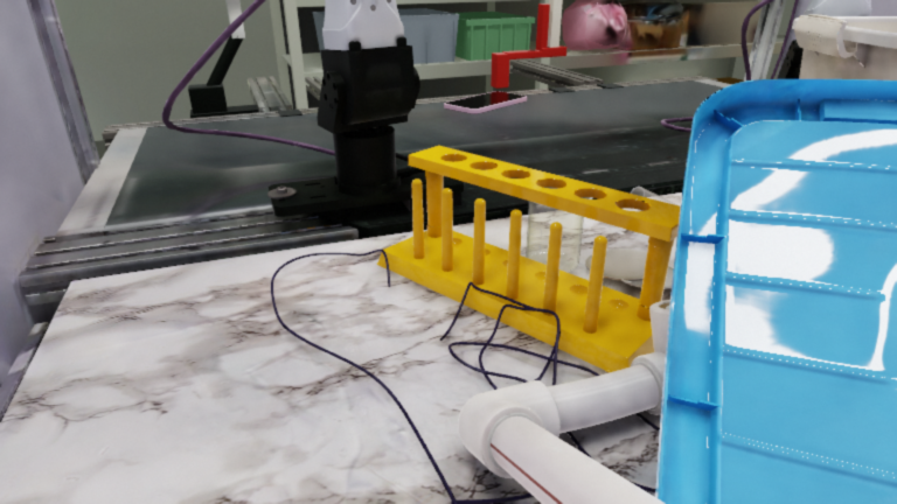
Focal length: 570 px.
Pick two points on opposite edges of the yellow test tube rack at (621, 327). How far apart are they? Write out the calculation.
Physical size ≈ 19.8 cm
Edges: (413, 231), (663, 294)
Size in pixels = sqrt((663 - 413)^2 + (294 - 231)^2) = 258 px
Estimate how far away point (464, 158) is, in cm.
48.4
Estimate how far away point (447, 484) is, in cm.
28.6
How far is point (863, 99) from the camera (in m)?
0.348
